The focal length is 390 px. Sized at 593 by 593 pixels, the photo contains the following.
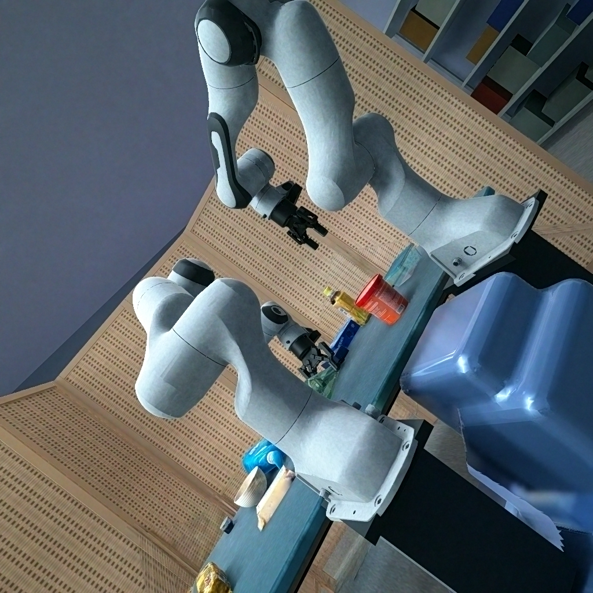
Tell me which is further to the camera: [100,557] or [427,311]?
[100,557]

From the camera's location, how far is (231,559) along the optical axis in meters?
0.997

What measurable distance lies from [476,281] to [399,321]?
0.305 m

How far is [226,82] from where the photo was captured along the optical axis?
31.18 inches

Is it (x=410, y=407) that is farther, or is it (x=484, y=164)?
(x=410, y=407)

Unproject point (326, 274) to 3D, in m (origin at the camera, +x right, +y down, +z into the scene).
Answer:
(0.160, -0.117, 2.034)

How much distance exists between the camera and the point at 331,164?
745 millimetres

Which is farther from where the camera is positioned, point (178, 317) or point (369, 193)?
point (369, 193)

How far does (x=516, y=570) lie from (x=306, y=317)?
1593 millimetres

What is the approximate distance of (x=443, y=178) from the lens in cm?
160.0

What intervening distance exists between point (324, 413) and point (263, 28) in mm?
638

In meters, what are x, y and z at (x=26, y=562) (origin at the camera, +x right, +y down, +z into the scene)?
(-0.892, 0.880, 1.280)

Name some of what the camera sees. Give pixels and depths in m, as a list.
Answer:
- beige bowl (257,486): 1.115 m
- yellow tea bottle (357,314): 1.452 m

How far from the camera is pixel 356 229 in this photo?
1.866 meters

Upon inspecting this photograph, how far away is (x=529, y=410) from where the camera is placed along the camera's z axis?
48.2cm

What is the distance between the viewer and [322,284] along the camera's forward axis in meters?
2.052

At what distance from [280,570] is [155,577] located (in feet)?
3.302

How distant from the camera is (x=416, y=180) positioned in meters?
0.781
